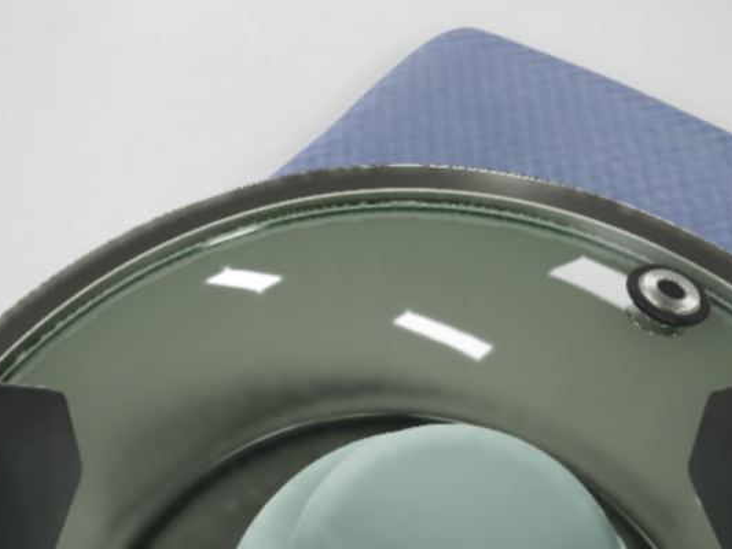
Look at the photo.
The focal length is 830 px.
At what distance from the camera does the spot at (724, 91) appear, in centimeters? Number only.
32.5

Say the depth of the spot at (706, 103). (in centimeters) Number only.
32.1

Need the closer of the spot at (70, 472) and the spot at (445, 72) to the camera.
spot at (70, 472)

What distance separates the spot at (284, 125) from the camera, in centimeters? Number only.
31.2

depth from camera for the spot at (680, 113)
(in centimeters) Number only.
29.9

